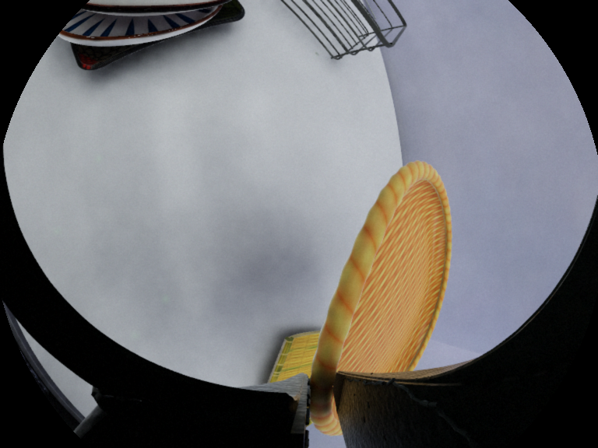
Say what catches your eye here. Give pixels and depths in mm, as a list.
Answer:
- round woven disc (407, 261): 122 mm
- wire dish rack (373, 24): 175 mm

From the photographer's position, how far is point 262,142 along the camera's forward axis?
22.3 cm

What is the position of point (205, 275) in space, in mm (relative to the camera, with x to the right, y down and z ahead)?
(-93, 52, 194)

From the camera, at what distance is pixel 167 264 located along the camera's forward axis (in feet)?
0.553

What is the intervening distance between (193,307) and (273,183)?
16.2 cm

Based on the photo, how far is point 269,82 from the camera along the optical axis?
21.9 cm

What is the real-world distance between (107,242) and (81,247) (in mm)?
28

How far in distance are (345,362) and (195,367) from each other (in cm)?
19.6

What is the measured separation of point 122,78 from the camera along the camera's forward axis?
0.116 m

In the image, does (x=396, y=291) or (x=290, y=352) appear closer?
(x=396, y=291)

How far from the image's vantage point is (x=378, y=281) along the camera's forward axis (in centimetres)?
9.8

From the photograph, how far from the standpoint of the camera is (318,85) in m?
0.270

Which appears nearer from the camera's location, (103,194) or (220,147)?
(103,194)

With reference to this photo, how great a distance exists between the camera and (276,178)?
23.9 centimetres

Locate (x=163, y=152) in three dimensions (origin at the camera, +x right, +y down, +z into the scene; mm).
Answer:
(-124, -66, 158)

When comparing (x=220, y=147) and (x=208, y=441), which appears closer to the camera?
(x=208, y=441)

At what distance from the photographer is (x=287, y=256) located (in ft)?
0.845

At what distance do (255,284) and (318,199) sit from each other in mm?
137
